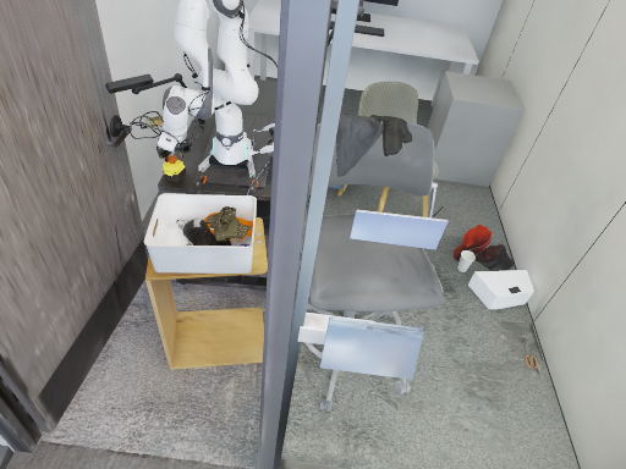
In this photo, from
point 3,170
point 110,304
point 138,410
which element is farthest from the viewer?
point 110,304

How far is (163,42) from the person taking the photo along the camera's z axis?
275.0 cm

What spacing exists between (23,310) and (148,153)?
4.771 feet

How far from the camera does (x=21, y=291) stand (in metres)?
1.500

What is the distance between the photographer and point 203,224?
5.916 ft

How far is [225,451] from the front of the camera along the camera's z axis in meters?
1.896

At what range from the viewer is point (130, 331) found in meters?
2.254

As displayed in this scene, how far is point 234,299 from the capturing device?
2.464m

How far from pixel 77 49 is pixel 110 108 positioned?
299mm

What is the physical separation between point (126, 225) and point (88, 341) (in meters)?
0.551

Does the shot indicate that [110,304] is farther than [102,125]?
Yes

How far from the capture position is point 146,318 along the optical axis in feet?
7.612

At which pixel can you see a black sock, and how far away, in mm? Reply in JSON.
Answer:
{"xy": [193, 230], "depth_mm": 1790}

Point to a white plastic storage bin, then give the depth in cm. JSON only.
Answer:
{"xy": [175, 252], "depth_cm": 160.8}

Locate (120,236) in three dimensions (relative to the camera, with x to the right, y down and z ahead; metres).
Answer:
(-0.903, 0.009, 2.104)

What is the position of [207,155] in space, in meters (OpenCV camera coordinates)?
(-0.493, -0.367, 2.090)

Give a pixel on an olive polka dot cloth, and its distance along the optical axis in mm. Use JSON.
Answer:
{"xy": [220, 230], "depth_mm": 1726}

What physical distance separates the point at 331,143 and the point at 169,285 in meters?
1.673

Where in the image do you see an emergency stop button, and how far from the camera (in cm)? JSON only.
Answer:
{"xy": [173, 166], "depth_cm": 190.3}

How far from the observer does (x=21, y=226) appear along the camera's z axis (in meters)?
1.437

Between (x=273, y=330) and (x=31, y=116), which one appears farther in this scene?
(x=31, y=116)
